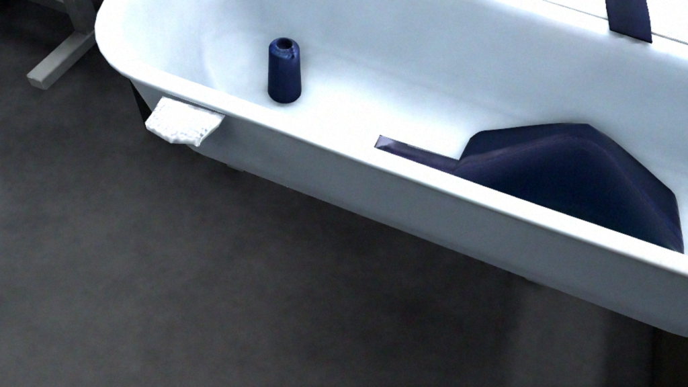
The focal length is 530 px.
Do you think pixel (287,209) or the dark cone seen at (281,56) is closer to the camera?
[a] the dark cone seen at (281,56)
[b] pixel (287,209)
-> a
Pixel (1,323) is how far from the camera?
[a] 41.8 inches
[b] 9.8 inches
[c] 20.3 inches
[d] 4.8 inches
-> a
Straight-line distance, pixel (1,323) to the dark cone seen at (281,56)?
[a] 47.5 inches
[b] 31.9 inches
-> b
